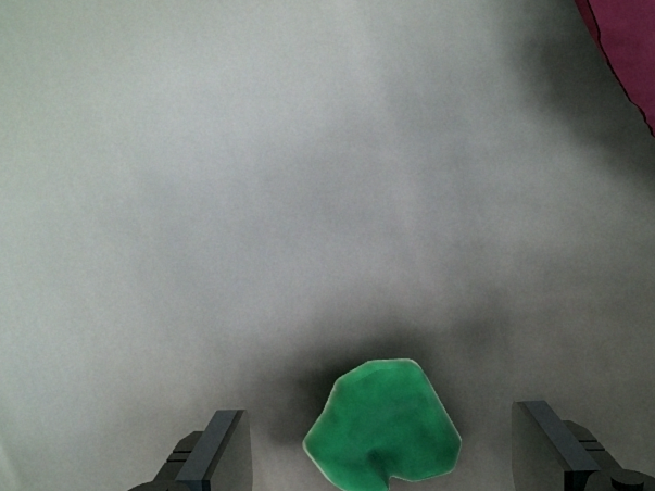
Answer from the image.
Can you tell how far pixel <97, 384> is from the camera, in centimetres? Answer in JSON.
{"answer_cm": 17.2}
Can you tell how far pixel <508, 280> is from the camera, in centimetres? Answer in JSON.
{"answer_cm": 16.4}
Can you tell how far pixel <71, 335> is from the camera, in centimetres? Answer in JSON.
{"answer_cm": 17.1}
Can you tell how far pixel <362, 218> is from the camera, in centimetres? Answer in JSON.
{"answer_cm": 16.4}
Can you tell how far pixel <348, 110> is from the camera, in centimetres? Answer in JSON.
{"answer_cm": 16.1}
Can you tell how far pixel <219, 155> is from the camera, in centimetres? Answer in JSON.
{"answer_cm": 16.4}
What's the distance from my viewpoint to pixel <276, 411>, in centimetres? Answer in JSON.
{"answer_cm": 17.1}
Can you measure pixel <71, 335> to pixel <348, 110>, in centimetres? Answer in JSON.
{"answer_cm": 9.5}
